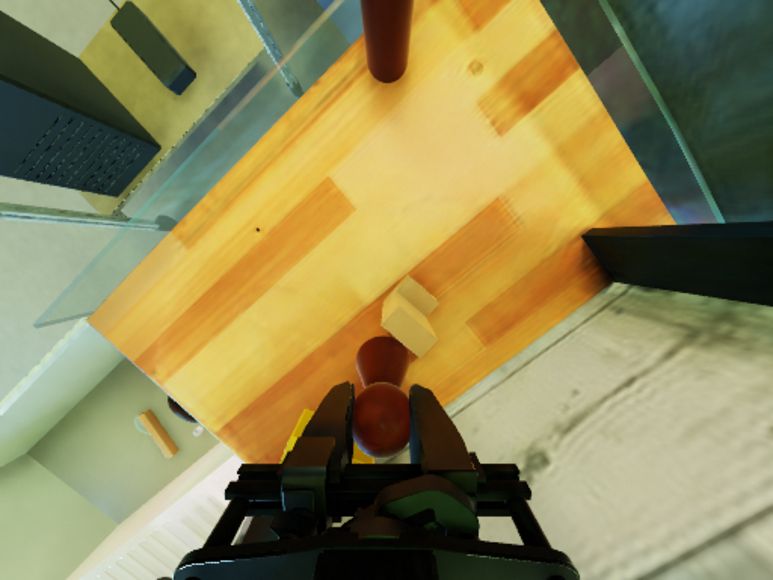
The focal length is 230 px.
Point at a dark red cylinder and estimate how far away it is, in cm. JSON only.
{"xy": [391, 15], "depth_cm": 10.9}
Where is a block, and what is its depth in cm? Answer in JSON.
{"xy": [408, 325], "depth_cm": 12.5}
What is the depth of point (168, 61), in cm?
43.9
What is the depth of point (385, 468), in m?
0.08
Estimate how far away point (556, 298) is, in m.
0.18
